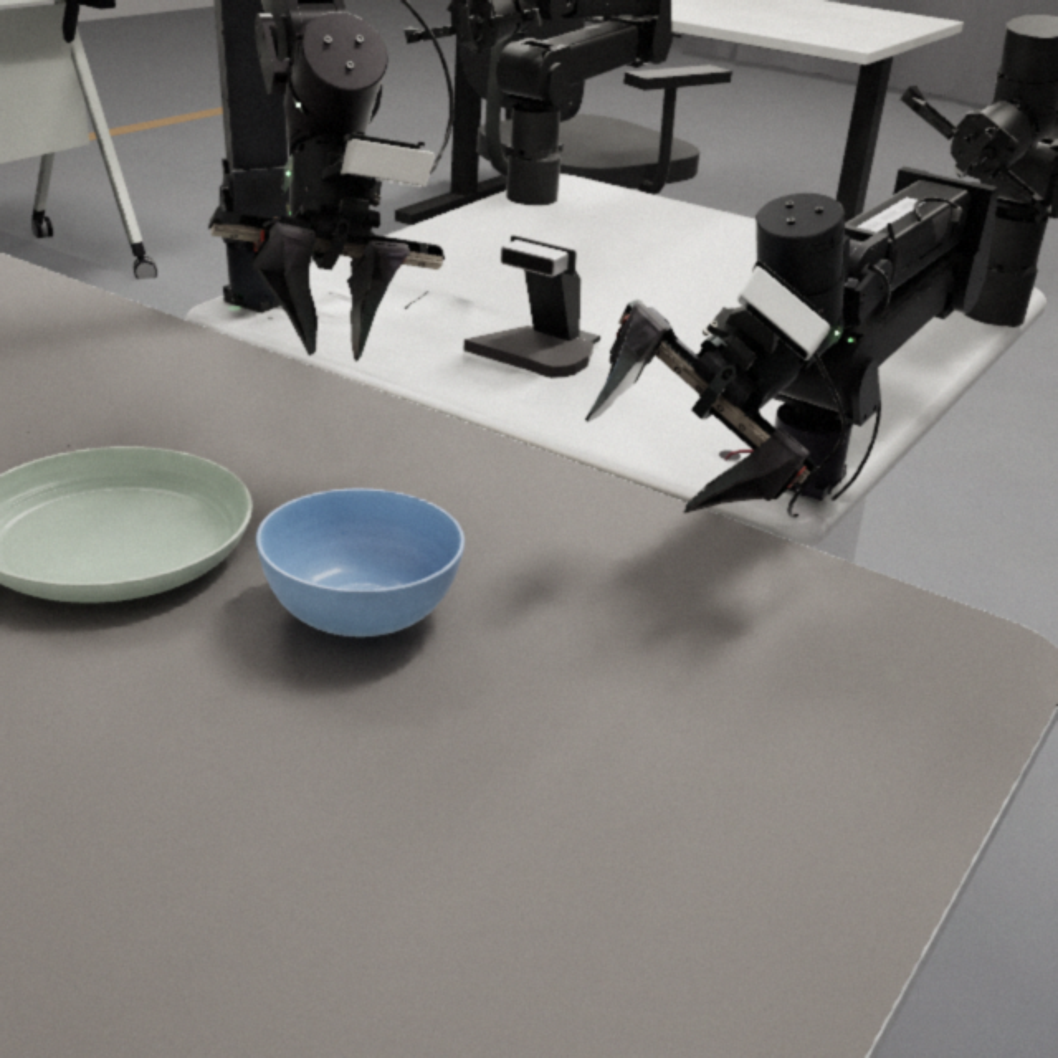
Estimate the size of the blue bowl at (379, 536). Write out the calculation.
Physical span ≈ 12.4 cm
Edges: (261, 562), (459, 562)
Span in pixels = 459 − 261 = 198 px
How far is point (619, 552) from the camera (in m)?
0.98
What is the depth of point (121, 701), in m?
0.79
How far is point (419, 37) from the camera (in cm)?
151.4
